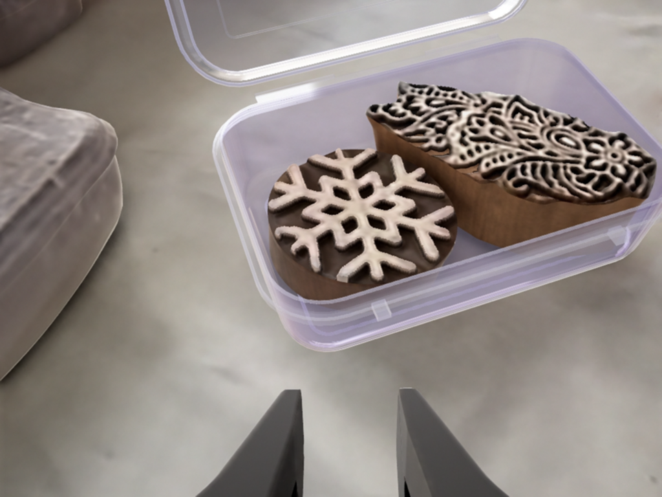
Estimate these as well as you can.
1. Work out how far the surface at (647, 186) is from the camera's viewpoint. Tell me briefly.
Roughly 0.213 metres.
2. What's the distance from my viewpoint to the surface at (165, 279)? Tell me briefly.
Close to 0.238 metres.
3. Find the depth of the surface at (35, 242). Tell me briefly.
Somewhere near 0.206 metres.
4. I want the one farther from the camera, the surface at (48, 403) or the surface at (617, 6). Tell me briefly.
The surface at (617, 6), I'd say.
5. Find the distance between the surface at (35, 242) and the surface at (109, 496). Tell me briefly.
Estimated: 0.077 metres.
